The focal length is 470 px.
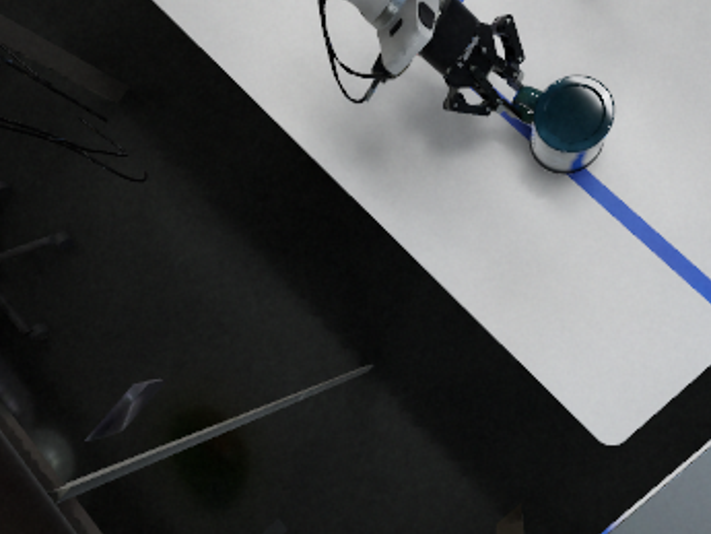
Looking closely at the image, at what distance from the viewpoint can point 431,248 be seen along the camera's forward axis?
0.71 metres

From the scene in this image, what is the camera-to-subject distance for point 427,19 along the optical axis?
20.11 inches

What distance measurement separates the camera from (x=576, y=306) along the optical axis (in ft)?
2.08

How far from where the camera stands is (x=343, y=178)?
0.76 metres

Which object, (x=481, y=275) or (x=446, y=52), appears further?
(x=481, y=275)

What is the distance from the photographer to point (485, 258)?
679mm

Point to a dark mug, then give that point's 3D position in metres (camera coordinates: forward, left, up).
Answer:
(559, 132), at (0.573, -0.256, 0.166)

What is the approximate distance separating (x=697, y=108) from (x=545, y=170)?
211 millimetres

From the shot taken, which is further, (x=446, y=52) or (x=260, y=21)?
(x=260, y=21)

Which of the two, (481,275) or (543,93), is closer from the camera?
(543,93)

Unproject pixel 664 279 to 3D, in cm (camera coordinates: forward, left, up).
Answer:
(59.9, -42.3, -1.7)

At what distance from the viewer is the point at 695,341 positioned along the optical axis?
58.2 centimetres

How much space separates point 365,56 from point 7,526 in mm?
703

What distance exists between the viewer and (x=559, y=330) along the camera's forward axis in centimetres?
63.9

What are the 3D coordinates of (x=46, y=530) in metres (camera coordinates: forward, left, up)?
(0.364, 0.223, -0.194)

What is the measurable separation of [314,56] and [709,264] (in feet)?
2.17

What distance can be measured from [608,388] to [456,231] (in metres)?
0.31

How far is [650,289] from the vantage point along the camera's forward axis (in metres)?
0.60
